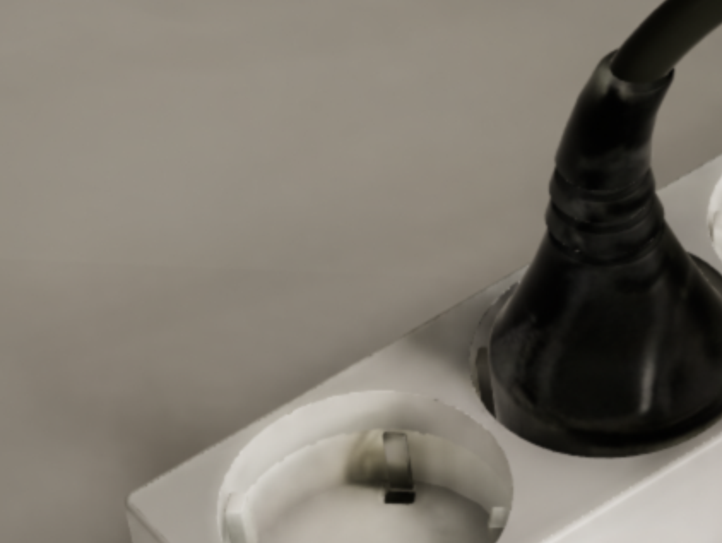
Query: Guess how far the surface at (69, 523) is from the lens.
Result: Around 572mm.
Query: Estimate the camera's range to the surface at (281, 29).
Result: Roughly 648mm from the viewpoint.
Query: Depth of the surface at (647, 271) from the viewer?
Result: The camera is 507mm from the surface at (647, 271).
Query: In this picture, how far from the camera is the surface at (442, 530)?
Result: The surface at (442, 530) sits about 531mm away.
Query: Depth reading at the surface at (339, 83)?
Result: Depth: 637mm.
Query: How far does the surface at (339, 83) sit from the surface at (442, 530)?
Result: It's about 126mm.
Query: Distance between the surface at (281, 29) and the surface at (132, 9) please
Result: Roughly 27mm in a straight line.
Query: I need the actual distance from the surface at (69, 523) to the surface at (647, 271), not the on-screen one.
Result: Looks like 111mm.
